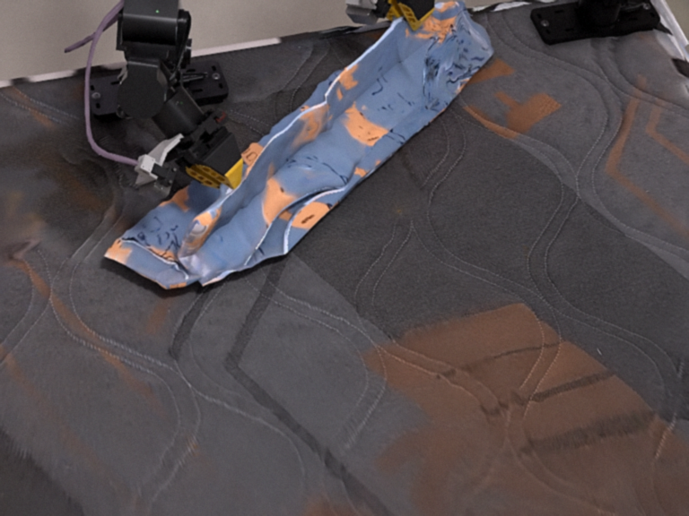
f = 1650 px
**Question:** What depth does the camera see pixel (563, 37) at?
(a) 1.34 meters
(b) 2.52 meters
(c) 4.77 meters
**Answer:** (b) 2.52 meters

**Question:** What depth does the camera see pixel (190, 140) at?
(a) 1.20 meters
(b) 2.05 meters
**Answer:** (b) 2.05 meters

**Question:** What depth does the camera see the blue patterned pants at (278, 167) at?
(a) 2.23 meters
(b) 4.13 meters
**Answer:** (a) 2.23 meters

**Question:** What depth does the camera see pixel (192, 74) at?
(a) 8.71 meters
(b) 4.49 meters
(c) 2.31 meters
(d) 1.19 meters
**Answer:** (c) 2.31 meters

